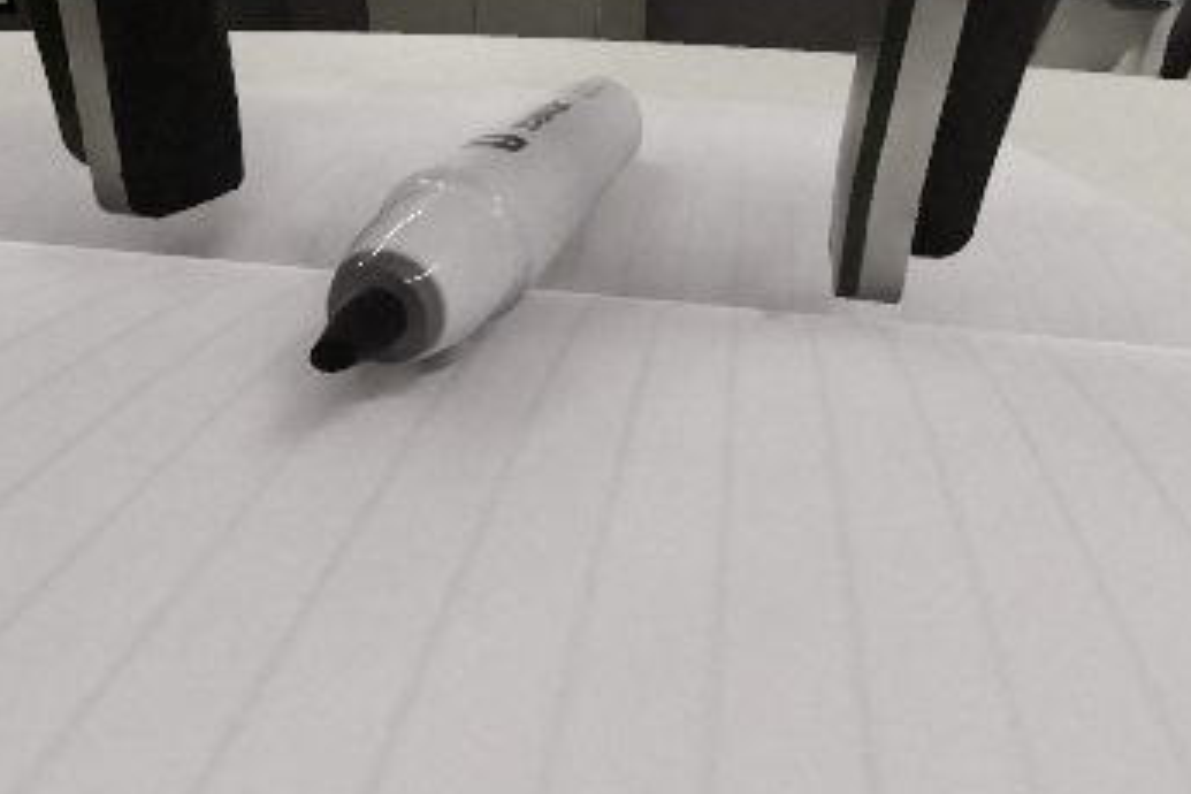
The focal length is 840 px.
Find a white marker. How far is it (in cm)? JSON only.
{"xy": [409, 288], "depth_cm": 6.4}
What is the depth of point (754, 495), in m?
0.060
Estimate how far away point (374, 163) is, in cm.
15.1
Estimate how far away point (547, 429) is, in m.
0.067
